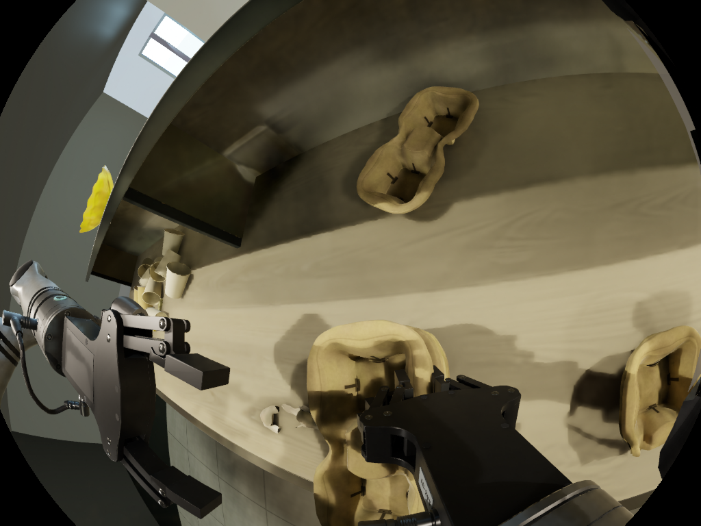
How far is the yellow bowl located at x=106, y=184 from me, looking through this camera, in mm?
430
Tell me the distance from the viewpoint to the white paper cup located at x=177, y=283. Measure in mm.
602
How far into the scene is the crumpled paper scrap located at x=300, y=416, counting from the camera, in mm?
308
